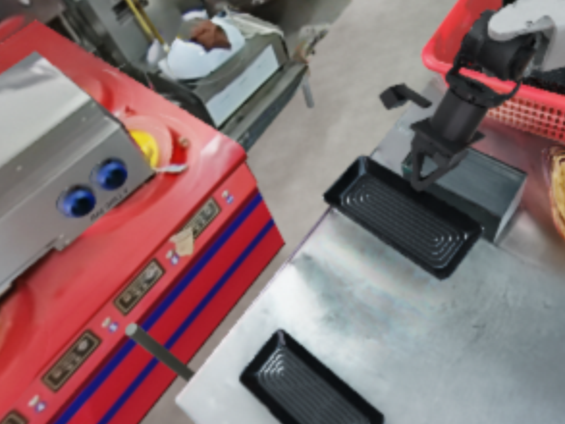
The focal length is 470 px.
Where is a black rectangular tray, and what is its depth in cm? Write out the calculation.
Location: (440, 236)
Opposite edges: (343, 171), (466, 255)
Size in pixels = √((466 − 343)² + (255 − 171)²) = 149 px
Actual size ≈ 21.0 cm
Depth = focal length × actual size ÷ size in pixels = 470 × 21.0 ÷ 149 = 66.2 cm
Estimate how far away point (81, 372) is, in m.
1.067
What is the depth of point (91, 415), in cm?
117.3
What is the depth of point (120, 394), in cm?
122.9
